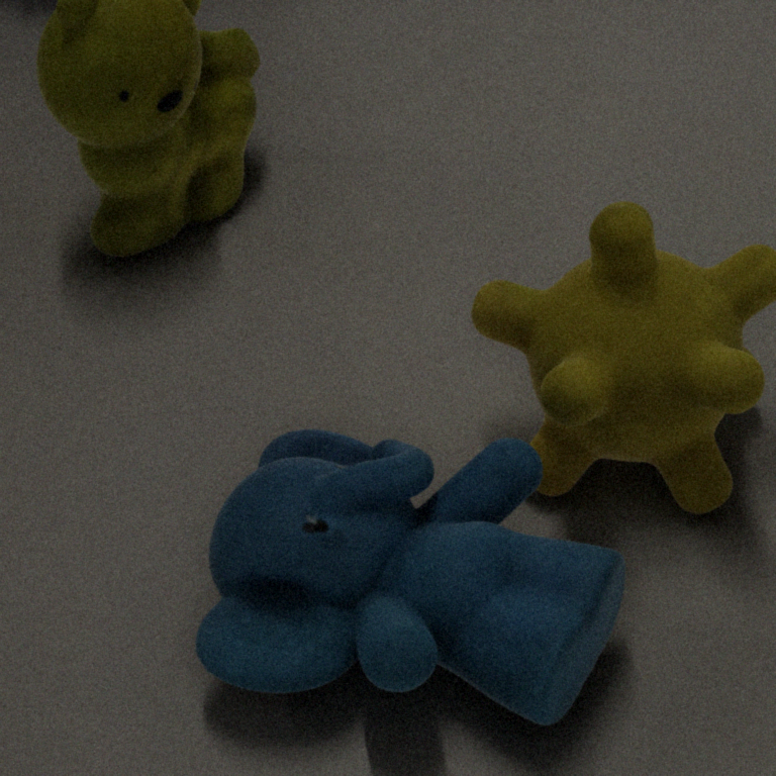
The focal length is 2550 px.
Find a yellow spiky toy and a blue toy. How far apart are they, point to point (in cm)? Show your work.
Yellow spiky toy: pixel (626, 370), depth ≈ 57.1 cm
Blue toy: pixel (329, 519), depth ≈ 54.6 cm
Gap across the image ≈ 7.3 cm
Depth gap = 57.1 − 54.6 = 2.5 cm
Straight-line distance = √(gap across the image² + depth gap²) = √(7.3² + 2.5²) = 7.7 cm
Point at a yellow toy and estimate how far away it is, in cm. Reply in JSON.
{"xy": [108, 61], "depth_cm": 62.8}
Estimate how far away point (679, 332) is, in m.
0.57
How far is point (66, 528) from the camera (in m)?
0.60
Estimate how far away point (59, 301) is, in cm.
66.3
